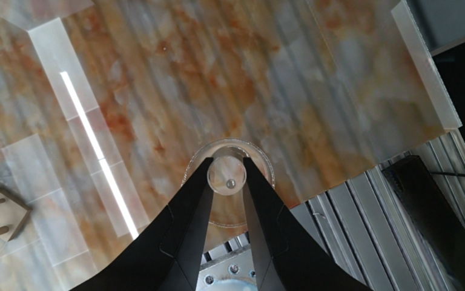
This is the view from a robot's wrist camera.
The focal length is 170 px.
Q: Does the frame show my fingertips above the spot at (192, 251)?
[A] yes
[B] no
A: A
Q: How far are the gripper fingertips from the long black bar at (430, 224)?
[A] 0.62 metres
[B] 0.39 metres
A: B
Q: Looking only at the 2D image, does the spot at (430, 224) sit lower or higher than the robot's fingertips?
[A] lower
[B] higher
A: A
